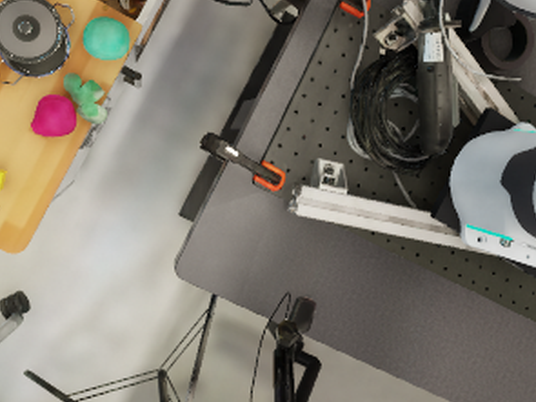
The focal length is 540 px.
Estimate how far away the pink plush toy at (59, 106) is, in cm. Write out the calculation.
Actual size ~ 10.5 cm
Edges: (34, 115), (103, 91)
Size in pixels = sqrt((103 - 34)**2 + (115 - 91)**2) = 73 px
Distance from the camera = focal length * actual size / size in pixels = 540 * 10.5 / 73 = 77.7 cm
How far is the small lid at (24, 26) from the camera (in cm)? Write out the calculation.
Actual size ~ 10.0 cm
Edges: (0, 2), (52, 54)
Size in pixels = sqrt((52 - 0)**2 + (54 - 2)**2) = 74 px
Distance from the camera = focal length * actual size / size in pixels = 540 * 10.0 / 74 = 73.0 cm
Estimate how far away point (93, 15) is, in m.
0.826
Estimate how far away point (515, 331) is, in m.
0.832
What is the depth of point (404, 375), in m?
0.796
